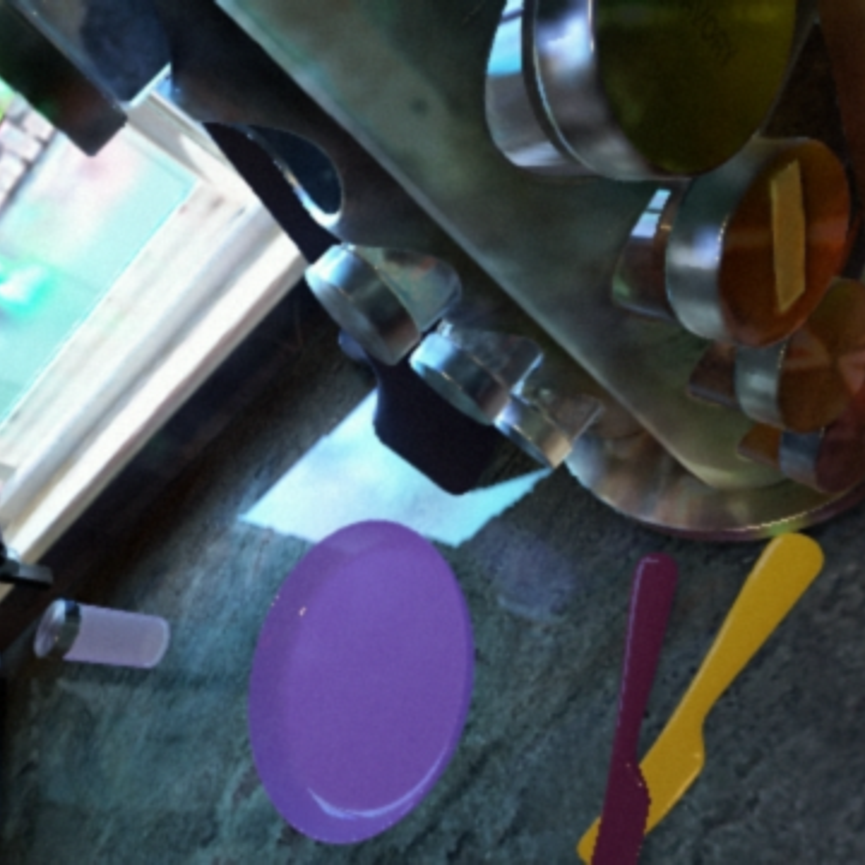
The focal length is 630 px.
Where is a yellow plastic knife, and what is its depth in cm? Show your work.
Position in the image: (782, 568)
Opposite edges: (650, 797), (806, 535)
Span in pixels = √((806 − 650)² + (797 − 535)²) = 305 px
Physical span ≈ 13.3 cm
Distance = focal length × physical span ÷ span in pixels = 630 × 13.3 ÷ 305 = 27.5 cm
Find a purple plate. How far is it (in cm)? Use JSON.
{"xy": [323, 690], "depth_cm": 41.6}
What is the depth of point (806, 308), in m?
0.15
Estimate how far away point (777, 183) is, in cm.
12.7
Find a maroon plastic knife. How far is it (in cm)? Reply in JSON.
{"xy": [654, 575], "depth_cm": 30.4}
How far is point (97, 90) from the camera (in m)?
0.14
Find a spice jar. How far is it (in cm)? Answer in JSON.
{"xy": [782, 207], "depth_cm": 13.0}
